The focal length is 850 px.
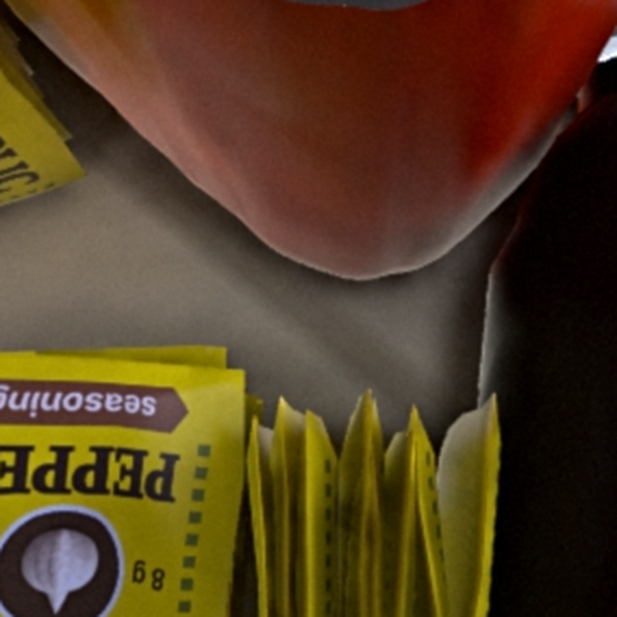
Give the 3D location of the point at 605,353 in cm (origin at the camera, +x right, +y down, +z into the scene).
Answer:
(5.0, 0.8, 14.1)

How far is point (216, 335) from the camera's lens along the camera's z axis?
0.662 ft

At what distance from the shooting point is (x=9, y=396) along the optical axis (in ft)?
0.509

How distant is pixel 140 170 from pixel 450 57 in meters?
0.125

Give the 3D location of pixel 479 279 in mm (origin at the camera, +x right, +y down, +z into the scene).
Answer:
(40, -6, 202)

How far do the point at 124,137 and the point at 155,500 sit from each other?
0.327ft

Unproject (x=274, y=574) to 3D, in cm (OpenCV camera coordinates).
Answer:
(-0.5, 4.3, 13.3)

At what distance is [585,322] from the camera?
0.144 metres

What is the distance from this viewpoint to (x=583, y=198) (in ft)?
0.507

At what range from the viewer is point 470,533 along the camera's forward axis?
13.5 cm

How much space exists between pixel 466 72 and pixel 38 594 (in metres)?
0.114

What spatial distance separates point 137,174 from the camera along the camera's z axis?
0.213 meters

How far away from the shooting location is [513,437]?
0.487 feet

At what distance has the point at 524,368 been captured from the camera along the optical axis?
150mm

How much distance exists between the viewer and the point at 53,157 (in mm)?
197
